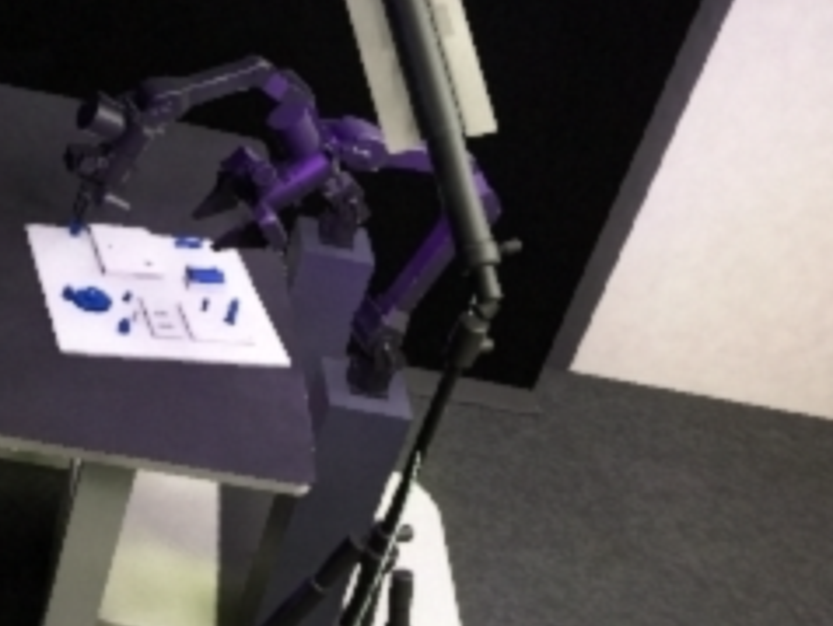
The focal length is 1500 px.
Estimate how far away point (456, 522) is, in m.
3.698
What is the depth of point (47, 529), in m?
3.293
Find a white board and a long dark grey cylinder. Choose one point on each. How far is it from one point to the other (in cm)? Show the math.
White board: pixel (155, 337), depth ≈ 240.6 cm
Long dark grey cylinder: pixel (425, 22), depth ≈ 176.4 cm
Offset in the image plane ≈ 49.9 cm
Depth offset = 240.6 - 176.4 = 64.2 cm
Straight-line distance = √(offset in the image plane² + depth offset²) = √(49.9² + 64.2²) = 81.3 cm
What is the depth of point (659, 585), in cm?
369.4
